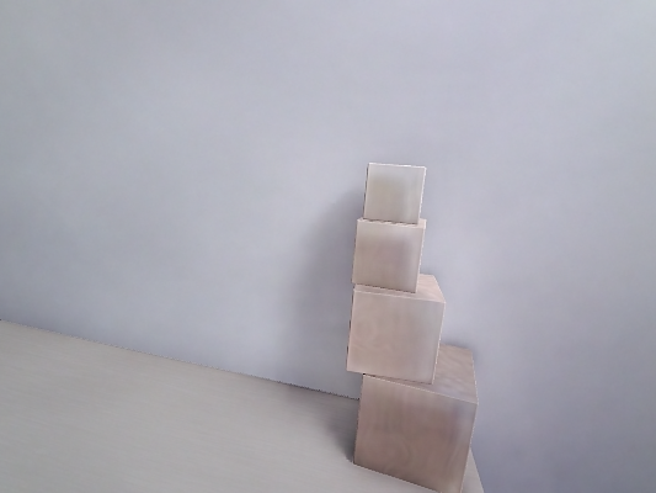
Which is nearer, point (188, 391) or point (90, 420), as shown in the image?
point (90, 420)

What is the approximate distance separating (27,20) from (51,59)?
0.04 meters

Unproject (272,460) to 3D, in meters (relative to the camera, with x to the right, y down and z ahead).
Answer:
(-0.044, 0.168, 0.284)

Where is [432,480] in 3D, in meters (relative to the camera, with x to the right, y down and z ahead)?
(0.077, 0.171, 0.268)

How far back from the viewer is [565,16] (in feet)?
0.87

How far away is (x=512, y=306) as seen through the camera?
0.32 meters

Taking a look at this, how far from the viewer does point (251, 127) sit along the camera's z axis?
1.104 feet

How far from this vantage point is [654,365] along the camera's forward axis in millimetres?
298

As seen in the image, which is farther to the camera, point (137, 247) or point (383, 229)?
point (137, 247)

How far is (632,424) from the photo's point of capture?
311mm

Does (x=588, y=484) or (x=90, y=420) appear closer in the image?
(x=90, y=420)

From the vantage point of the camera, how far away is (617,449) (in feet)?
1.04

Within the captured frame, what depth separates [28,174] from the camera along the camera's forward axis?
1.342ft

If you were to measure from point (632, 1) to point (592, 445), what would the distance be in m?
0.35

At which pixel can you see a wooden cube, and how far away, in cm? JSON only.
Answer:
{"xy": [394, 334], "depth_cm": 26.0}

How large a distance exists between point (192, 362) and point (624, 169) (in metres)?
0.44

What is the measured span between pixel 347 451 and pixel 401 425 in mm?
62

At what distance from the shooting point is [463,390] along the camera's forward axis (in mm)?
261
